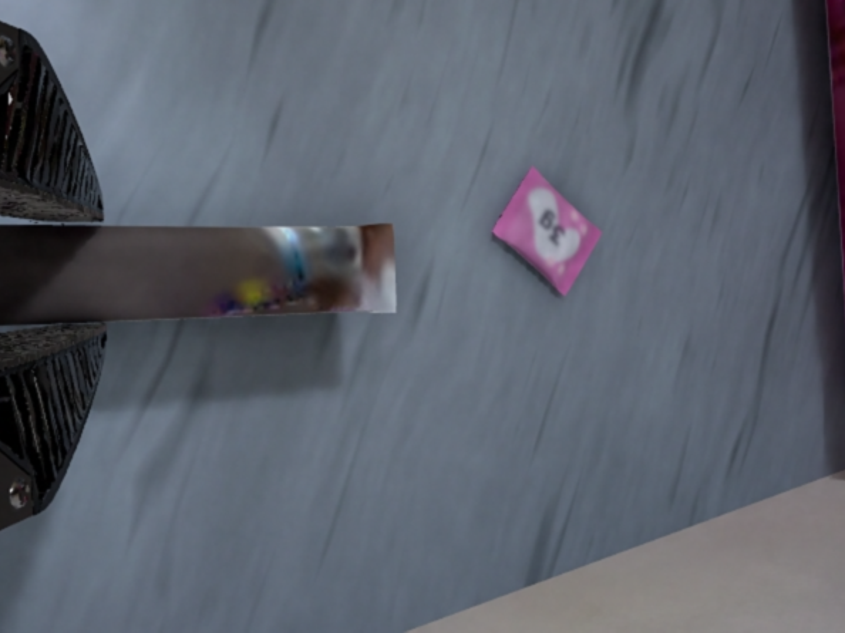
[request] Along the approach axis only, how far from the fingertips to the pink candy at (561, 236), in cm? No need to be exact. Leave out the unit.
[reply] 11
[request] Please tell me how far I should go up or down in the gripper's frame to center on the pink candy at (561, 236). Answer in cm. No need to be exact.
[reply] up by 1
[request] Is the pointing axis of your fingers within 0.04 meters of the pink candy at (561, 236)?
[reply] No.
